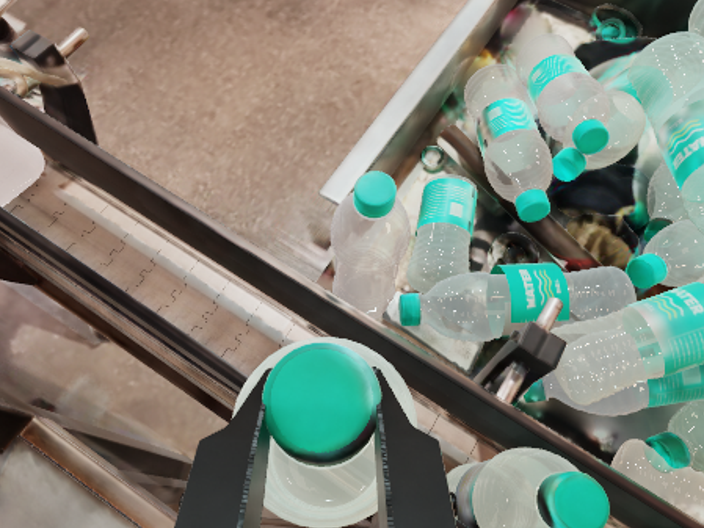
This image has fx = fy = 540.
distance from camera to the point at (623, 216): 0.598 meters.
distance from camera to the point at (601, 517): 0.262 meters.
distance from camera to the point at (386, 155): 0.578 meters.
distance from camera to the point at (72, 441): 0.608 meters.
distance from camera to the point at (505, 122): 0.578 meters.
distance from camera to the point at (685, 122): 0.504 meters.
